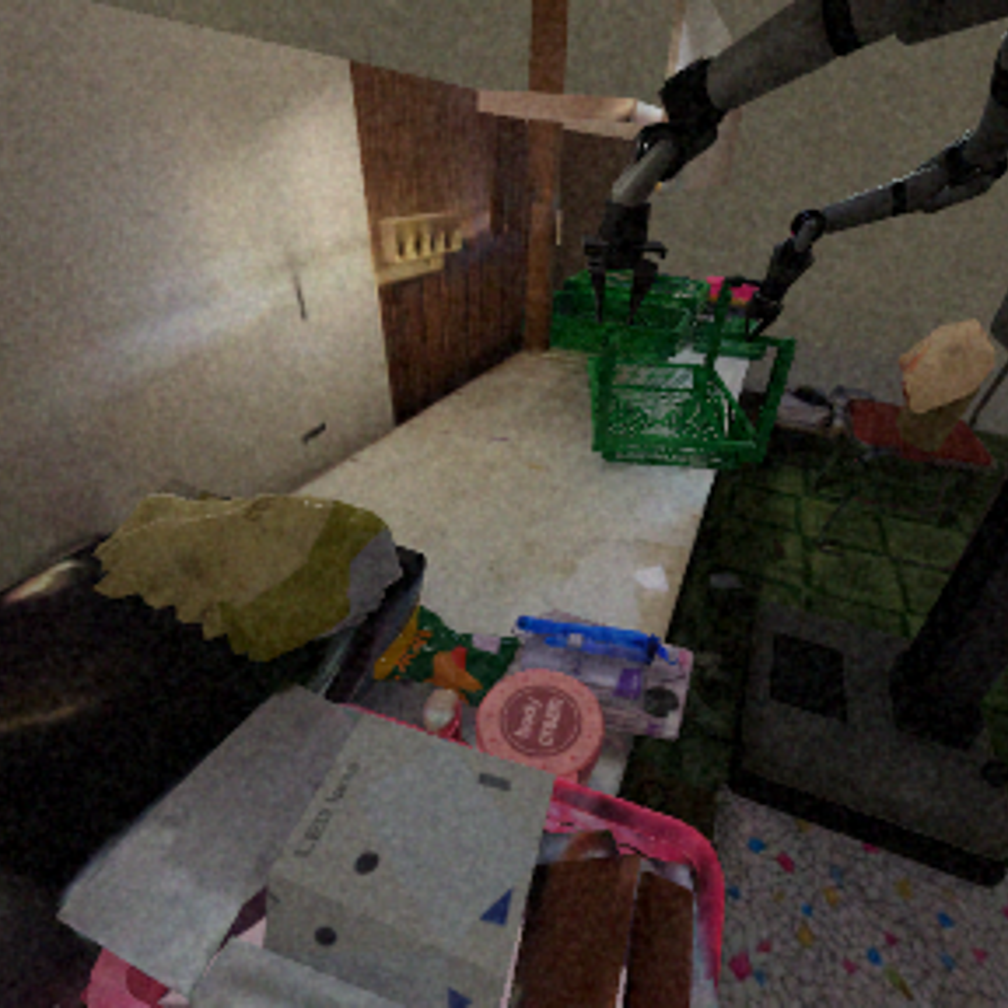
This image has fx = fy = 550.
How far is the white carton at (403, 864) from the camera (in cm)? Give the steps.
Real span: about 11.1 cm
Opposite edges: (294, 829), (524, 904)
Span in the image = sqrt((524 - 294)^2 + (904 - 829)^2) = 242 px
Depth = focal length * real span / span in the image = 550 * 11.1 / 242 = 25.2 cm
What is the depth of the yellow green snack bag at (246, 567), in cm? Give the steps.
Real span: about 10.3 cm
Opposite edges: (235, 654), (255, 500)
Span in the image = sqrt((255 - 235)^2 + (654 - 500)^2) = 155 px
Depth = focal length * real span / span in the image = 550 * 10.3 / 155 = 36.5 cm
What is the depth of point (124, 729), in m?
0.309
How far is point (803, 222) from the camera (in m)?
1.107
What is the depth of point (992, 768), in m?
1.003
